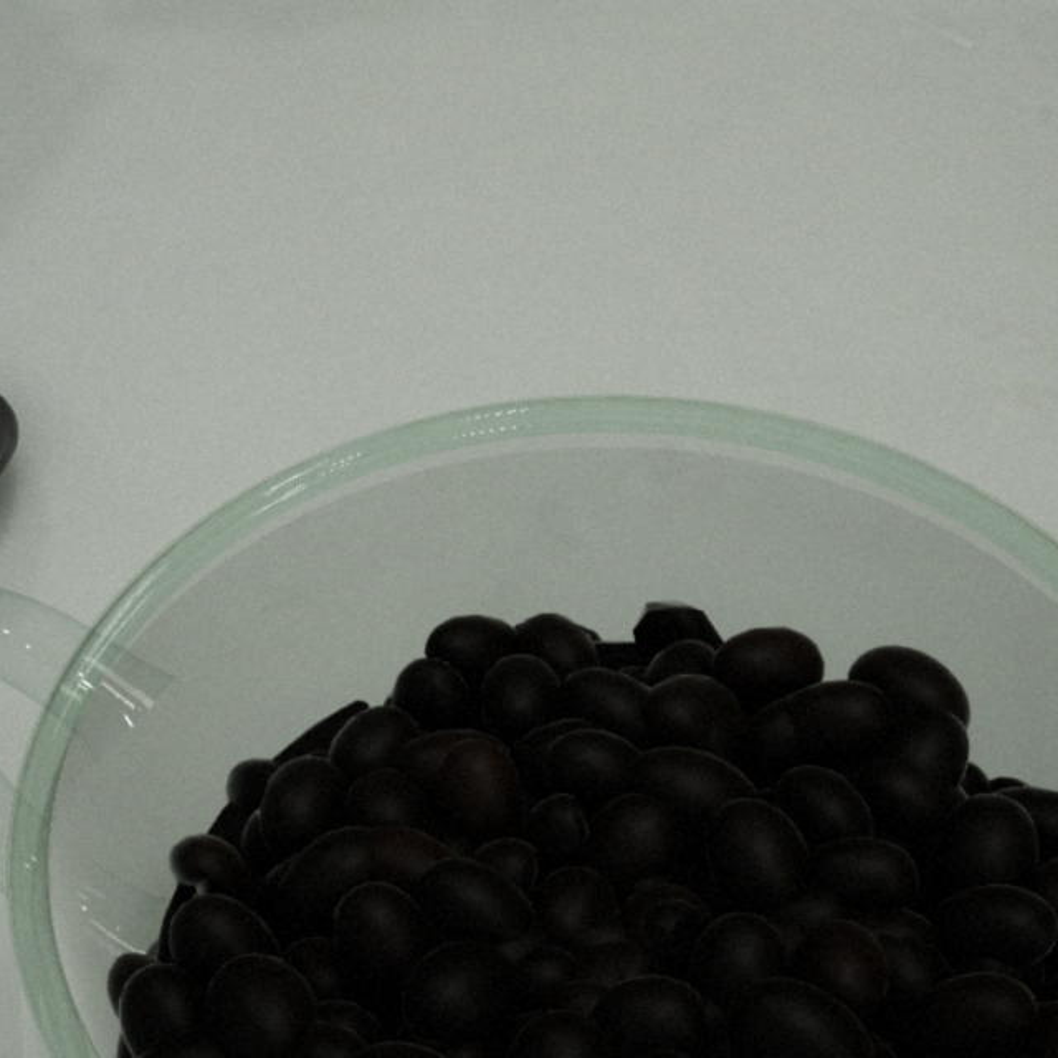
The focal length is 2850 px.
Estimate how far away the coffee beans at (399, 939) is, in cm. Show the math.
True span ≈ 1.4 cm
Edges: (334, 927), (510, 961)
Apparent span = √((510 - 334)² + (961 - 927)²) = 179 px
Depth = focal length × true span / apparent span = 2850 × 1.4 / 179 = 22.3 cm
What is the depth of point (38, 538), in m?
0.331
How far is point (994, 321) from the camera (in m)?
0.356
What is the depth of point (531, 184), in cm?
37.7
